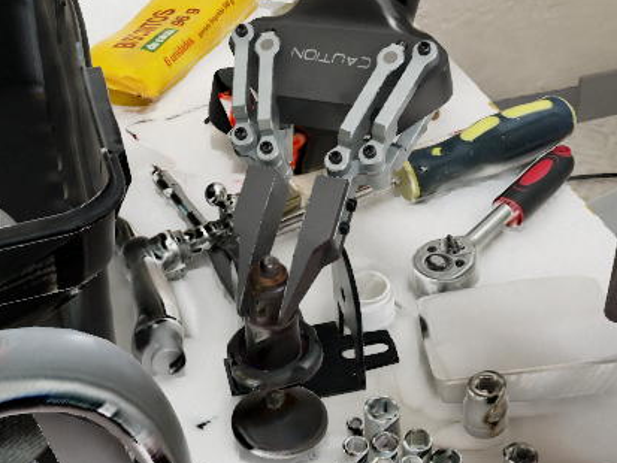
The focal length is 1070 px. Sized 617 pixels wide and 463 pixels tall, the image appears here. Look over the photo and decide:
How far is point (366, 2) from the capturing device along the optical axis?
1.440ft

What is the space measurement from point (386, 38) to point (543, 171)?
0.646 ft

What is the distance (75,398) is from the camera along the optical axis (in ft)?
1.19

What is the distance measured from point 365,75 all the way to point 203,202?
21.8 centimetres

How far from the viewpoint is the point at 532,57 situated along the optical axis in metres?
1.51

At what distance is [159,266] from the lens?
55.1 cm

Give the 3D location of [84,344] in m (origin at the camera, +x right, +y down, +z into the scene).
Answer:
(-0.079, 0.040, 0.370)

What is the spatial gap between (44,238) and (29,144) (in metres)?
0.35

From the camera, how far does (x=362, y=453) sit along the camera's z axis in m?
0.44

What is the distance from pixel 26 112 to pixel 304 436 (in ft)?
1.23

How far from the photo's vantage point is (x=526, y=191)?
58.8cm

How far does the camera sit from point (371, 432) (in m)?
0.46

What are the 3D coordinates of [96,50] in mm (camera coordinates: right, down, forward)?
(-150, -128, 746)

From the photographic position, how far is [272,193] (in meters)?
0.42

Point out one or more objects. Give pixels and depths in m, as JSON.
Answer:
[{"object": "grey curved pipe", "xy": [72, 392], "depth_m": 0.362}, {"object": "white plastic box", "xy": [543, 363], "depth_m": 0.477}]
